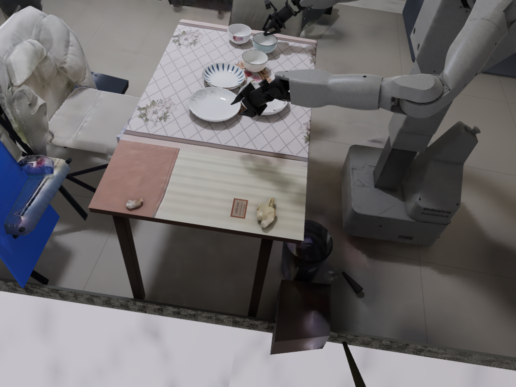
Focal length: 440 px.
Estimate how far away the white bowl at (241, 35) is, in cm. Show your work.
Real span ~ 11.2 cm
Edges: (227, 33), (251, 33)
Apparent span = 251 - 227 = 24 px
Distance from the camera = focal length * real span / apparent span = 440 * 11.2 / 24 = 205.3 cm
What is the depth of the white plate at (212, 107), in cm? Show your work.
Real span ~ 21.0 cm
Edges: (188, 104), (240, 104)
Apparent span = 240 - 188 = 52 px
Distance from the camera = focal length * real span / apparent span = 440 * 21.0 / 52 = 177.7 cm
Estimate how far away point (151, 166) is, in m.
1.54
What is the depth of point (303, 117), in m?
1.79
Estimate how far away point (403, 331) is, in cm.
202.8
